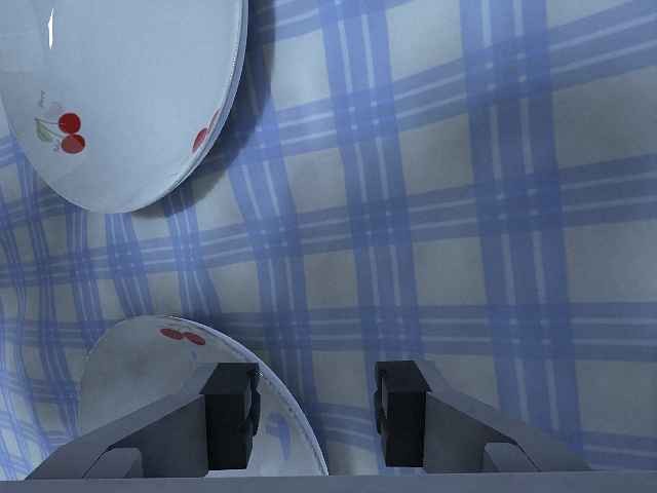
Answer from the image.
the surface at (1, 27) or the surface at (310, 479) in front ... the surface at (310, 479)
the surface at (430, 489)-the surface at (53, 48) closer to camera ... the surface at (430, 489)
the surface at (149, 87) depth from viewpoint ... 19.5 cm
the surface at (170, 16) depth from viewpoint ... 18.2 cm
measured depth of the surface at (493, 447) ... 5.3 cm
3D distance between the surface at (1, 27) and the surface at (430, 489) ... 31.5 cm
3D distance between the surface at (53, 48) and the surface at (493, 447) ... 30.5 cm
